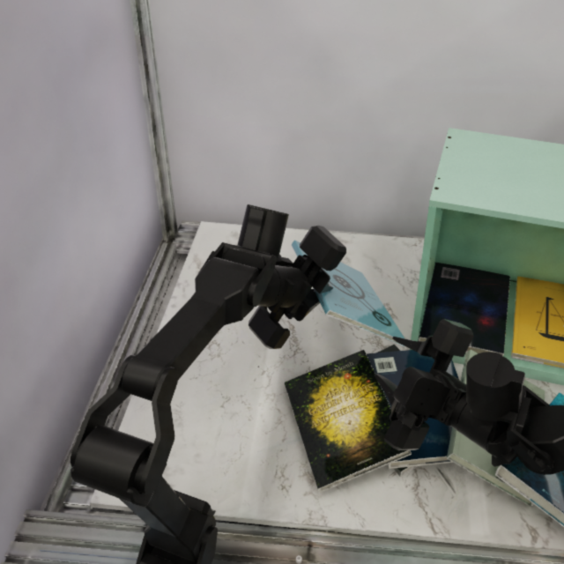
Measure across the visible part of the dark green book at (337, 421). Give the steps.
Physical span ≈ 15.0 cm
Opposite edges: (301, 437), (387, 401)
Apparent span = sqrt((387 - 301)^2 + (437 - 401)^2) = 93 px
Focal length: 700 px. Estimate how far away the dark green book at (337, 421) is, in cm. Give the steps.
Distance from the camera = focal length * physical span / apparent span = 700 * 15.0 / 93 = 112.9 cm
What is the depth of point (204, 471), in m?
1.086
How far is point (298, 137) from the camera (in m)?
1.466
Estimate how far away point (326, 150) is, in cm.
147.9
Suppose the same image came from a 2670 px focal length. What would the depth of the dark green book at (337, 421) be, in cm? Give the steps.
Distance from the camera = focal length * physical span / apparent span = 2670 * 15.0 / 93 = 430.6 cm
